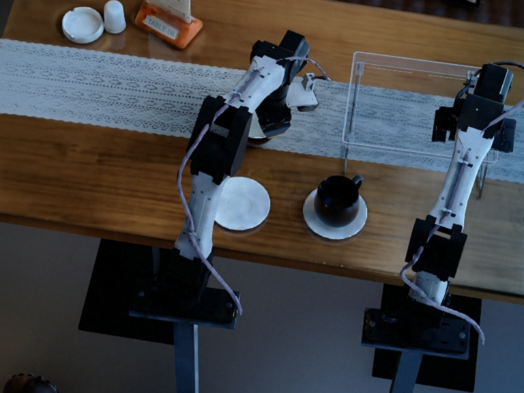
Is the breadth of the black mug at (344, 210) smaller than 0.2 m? yes
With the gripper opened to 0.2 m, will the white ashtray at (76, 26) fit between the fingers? yes
